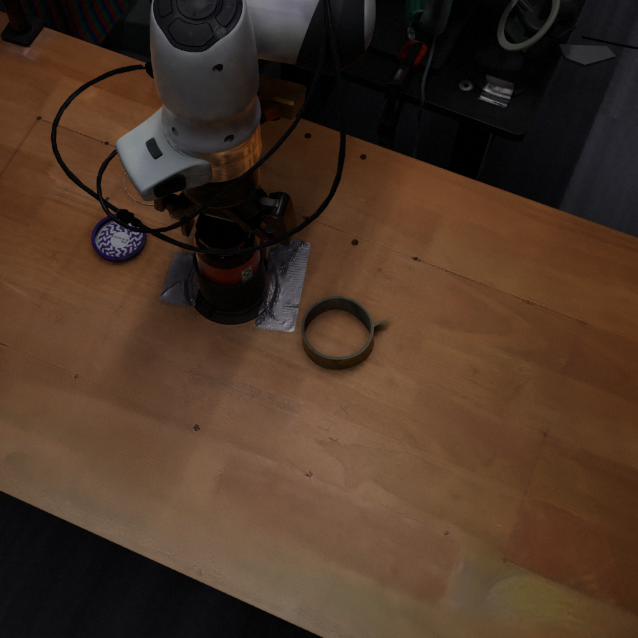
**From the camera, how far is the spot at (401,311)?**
about 1045 millimeters

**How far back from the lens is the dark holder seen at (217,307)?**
about 1029 millimeters

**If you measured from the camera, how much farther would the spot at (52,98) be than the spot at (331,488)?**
about 225 millimeters

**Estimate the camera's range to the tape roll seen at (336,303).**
about 1031 millimeters

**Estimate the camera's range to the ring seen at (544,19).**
about 1137 millimeters

